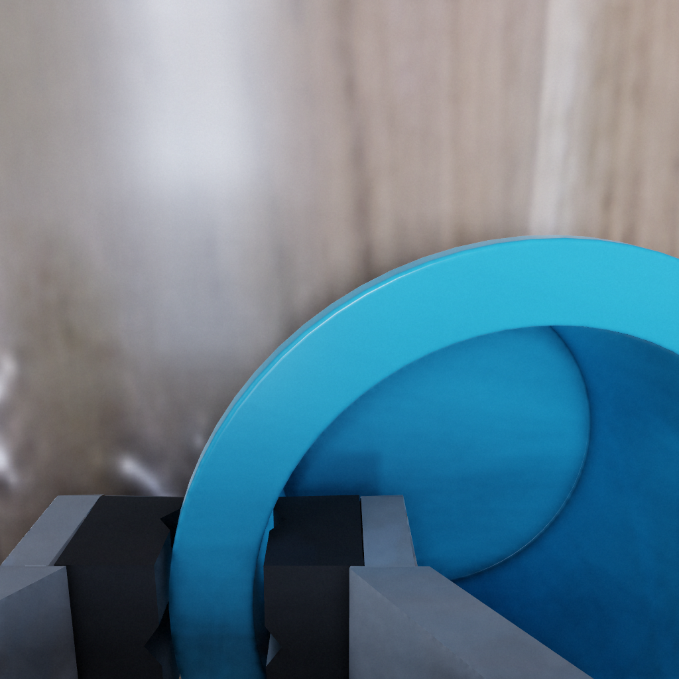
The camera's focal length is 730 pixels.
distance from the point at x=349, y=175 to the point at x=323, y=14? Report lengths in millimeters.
Roughly 22 mm.
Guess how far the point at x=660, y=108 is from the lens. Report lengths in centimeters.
Maybe 11 cm.
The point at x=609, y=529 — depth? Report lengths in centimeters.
11 cm from the camera.
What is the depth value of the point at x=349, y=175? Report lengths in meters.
The camera is 0.11 m from the point at x=349, y=175.
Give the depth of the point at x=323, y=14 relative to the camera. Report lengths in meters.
Estimated at 0.10 m.
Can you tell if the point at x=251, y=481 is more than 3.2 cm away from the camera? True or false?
True
